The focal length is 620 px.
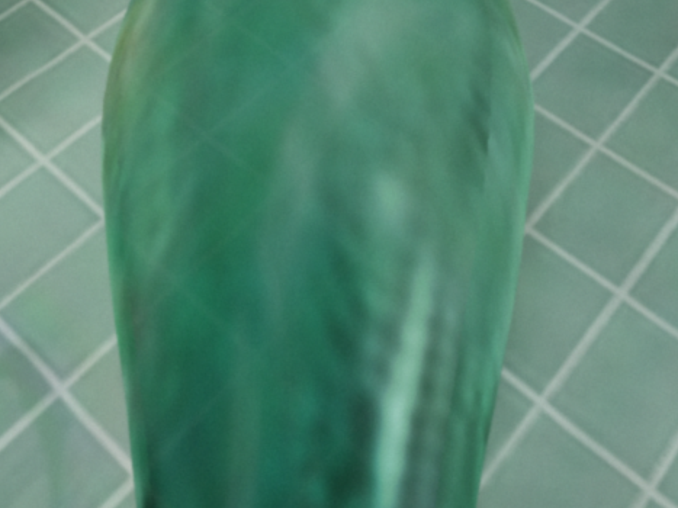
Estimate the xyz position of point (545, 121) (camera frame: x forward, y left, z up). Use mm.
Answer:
(232, -81, 52)

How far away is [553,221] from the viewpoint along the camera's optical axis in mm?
213

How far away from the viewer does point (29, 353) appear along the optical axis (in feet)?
0.69

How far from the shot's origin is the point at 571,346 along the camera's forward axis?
192 millimetres

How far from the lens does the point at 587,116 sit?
23.1 centimetres

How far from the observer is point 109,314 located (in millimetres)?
213

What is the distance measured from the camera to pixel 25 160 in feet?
0.80

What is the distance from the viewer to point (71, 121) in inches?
9.89

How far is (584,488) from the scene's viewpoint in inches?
6.84

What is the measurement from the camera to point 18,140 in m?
0.25
